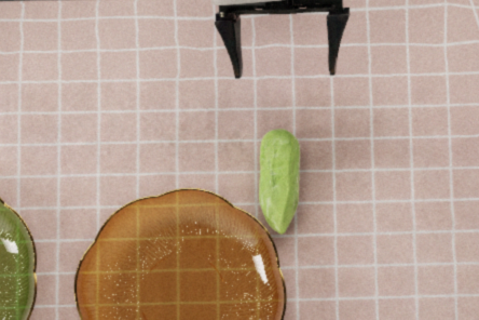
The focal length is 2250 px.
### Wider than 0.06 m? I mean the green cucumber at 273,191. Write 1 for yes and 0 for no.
0

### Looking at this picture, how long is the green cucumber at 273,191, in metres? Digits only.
0.12

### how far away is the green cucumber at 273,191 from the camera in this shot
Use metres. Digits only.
2.68

